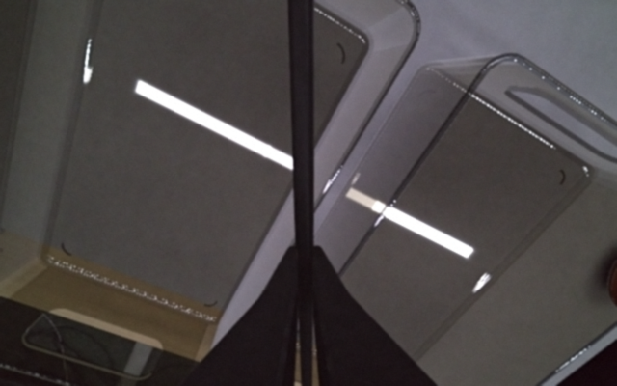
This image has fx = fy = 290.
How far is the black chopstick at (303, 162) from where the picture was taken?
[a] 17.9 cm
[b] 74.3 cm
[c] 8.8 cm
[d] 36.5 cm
[c]
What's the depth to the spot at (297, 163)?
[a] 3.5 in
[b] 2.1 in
[a]
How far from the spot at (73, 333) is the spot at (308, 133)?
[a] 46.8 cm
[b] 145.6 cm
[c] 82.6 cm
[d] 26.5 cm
[b]
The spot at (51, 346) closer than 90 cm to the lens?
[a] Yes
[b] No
[b]
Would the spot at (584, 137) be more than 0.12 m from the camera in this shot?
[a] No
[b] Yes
[b]
